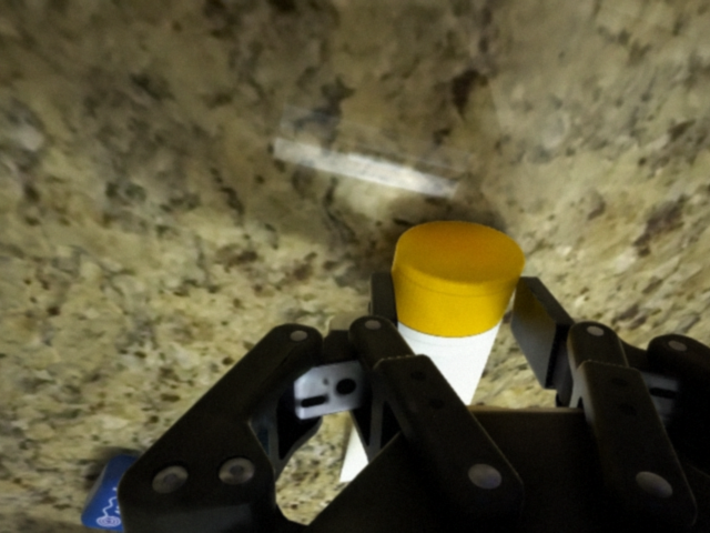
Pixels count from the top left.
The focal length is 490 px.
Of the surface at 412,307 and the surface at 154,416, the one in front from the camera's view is the surface at 412,307.
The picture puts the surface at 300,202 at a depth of 16.0 cm.
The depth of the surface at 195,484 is 7.6 cm.
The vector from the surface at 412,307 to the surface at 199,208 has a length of 7.5 cm.
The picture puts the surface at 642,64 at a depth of 14.6 cm.
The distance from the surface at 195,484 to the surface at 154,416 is 15.5 cm.
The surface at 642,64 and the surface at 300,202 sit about 11.5 cm from each other.
